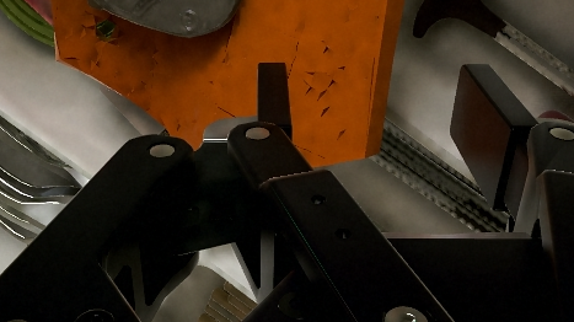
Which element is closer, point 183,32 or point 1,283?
point 1,283

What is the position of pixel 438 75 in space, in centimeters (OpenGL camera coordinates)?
(6.1, 3.5, -25.9)

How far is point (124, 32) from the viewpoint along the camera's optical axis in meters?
0.272

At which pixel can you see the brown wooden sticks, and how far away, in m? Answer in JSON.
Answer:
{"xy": [221, 294], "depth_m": 0.366}

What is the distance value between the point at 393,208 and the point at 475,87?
0.155m

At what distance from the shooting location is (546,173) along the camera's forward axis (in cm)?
10.7

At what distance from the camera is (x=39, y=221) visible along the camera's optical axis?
0.344m

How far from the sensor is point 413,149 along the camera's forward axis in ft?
0.925

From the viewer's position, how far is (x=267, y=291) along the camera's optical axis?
112 mm

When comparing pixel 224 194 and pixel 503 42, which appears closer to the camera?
pixel 224 194

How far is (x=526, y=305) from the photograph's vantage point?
0.089 metres

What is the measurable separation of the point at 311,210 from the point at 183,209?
0.033 meters

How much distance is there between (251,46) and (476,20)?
85mm

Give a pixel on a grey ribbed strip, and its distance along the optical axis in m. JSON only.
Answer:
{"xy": [386, 157], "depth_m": 0.285}

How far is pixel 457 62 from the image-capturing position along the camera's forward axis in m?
0.261

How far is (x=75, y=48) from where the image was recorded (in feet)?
0.871

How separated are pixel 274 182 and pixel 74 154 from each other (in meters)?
0.216

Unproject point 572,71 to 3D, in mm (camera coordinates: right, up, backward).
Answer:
(105, 33, -238)

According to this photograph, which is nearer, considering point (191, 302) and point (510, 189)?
point (510, 189)
